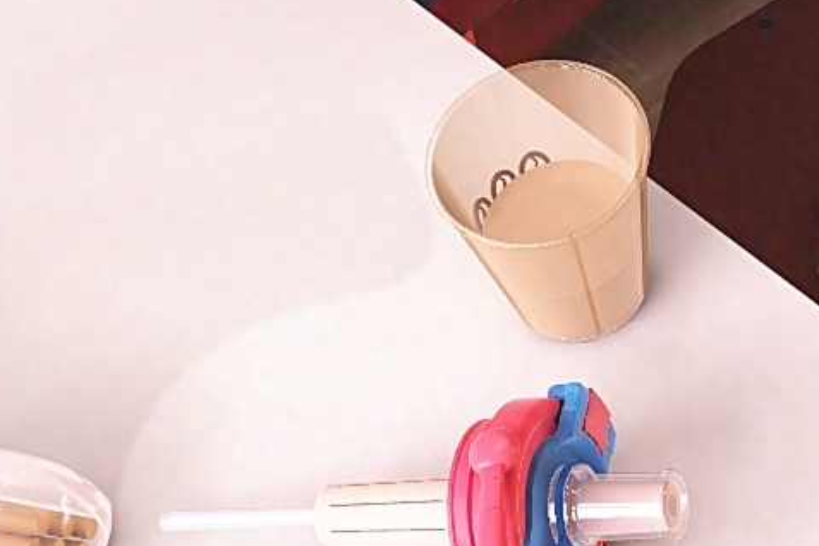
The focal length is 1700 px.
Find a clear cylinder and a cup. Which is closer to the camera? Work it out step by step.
Clear cylinder: at (663, 505), depth ≈ 62.7 cm
Cup: at (565, 232), depth ≈ 72.6 cm
Depths: 62.7 < 72.6
Closer: clear cylinder
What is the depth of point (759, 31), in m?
1.556
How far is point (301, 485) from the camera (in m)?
0.751
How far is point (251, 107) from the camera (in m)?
0.864
